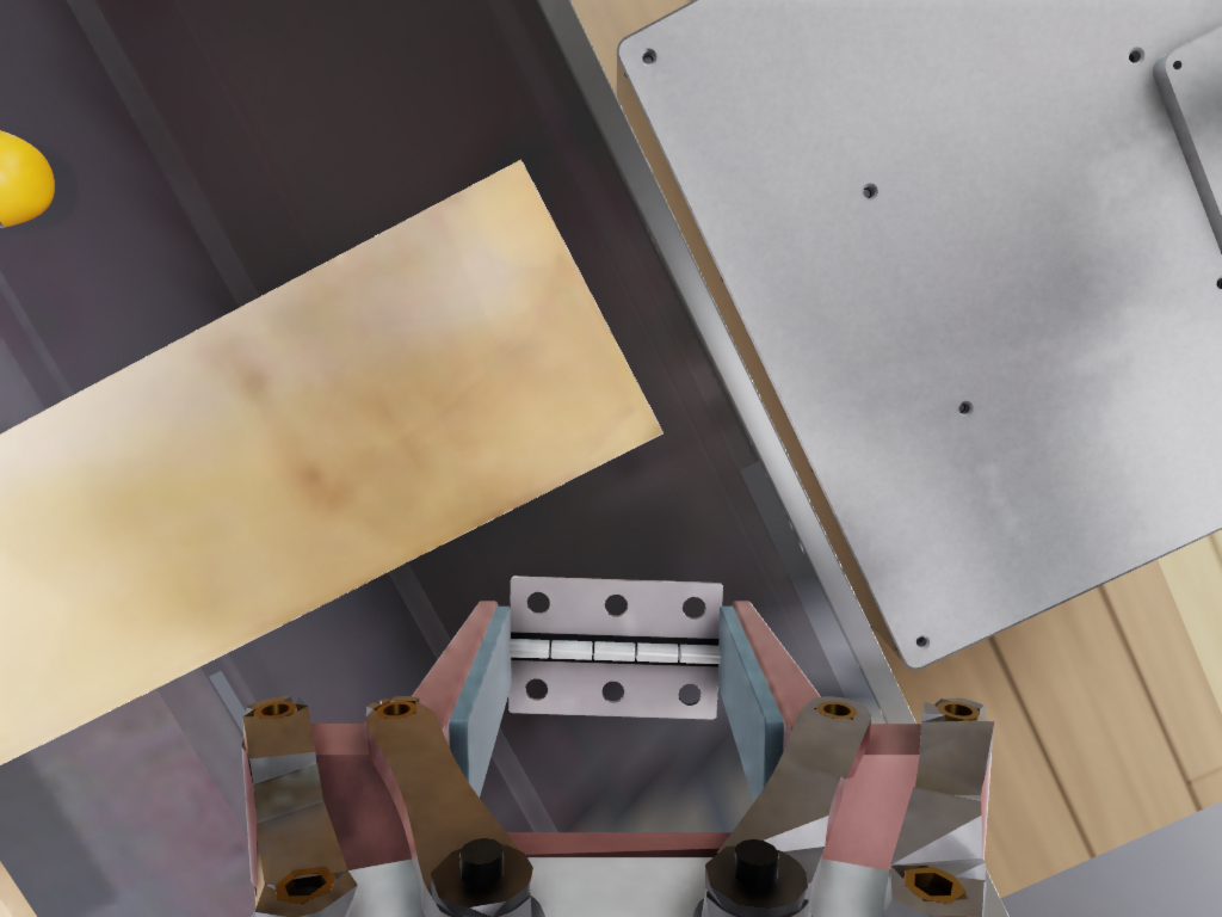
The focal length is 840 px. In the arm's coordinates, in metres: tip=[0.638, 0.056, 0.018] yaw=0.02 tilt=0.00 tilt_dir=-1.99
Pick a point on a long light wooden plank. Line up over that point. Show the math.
Long light wooden plank: pixel (501, 340)
Where the gripper would land: (614, 578)
Gap right in the picture ≈ -0.030 m
Gap up in the picture ≈ 0.070 m
Picture right, in the arm's axes = (cos(yaw), sin(yaw)) = (cos(0.02), sin(0.02)) = (1.000, 0.020)
Picture up, in the arm's axes = (-sin(yaw), cos(yaw)) = (-0.020, 1.000)
Move = gap right × picture right + gap up × picture up = -0.030 × (1.000, 0.020) + 0.070 × (-0.020, 1.000) = (-0.031, 0.069) m
Target = tip + move = (0.638, 0.056) + (-0.031, 0.069) = (0.607, 0.125) m
Distance to move = √((-0.031)² + 0.069²) = 0.076 m
Lined up before the move (within 0.02 m)? 0.076 ≥ 0.02, so no
